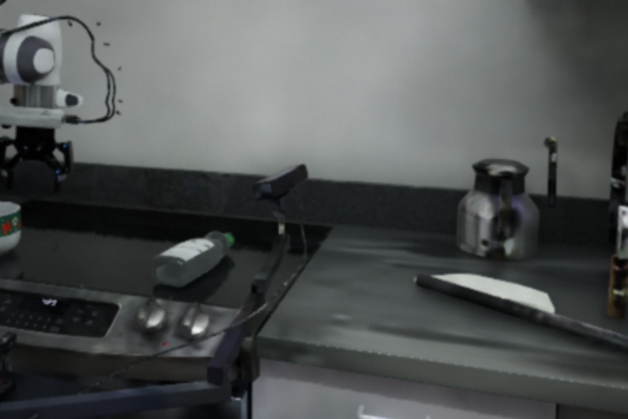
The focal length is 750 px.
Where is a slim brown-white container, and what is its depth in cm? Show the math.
Pixel: (619, 286)
Edges: (615, 317), (626, 207)
Size in the image = sqrt((626 - 615)^2 + (317 - 207)^2) = 111 px
True size ≈ 18.8 cm
Distance = focal length * true size / size in the image = 750 * 18.8 / 111 = 127.0 cm
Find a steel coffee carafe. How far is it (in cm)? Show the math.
Pixel: (486, 234)
Edges: (495, 259), (501, 159)
Size in the image = sqrt((501 - 495)^2 + (259 - 159)^2) = 100 px
True size ≈ 20.8 cm
Distance = focal length * true size / size in the image = 750 * 20.8 / 100 = 156.0 cm
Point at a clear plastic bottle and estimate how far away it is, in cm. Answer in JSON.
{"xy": [192, 255], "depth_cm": 136.4}
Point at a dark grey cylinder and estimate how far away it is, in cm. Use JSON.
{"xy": [476, 299], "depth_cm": 127.5}
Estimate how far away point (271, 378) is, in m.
1.194
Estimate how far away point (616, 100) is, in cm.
157.6
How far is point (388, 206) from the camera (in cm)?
173.0
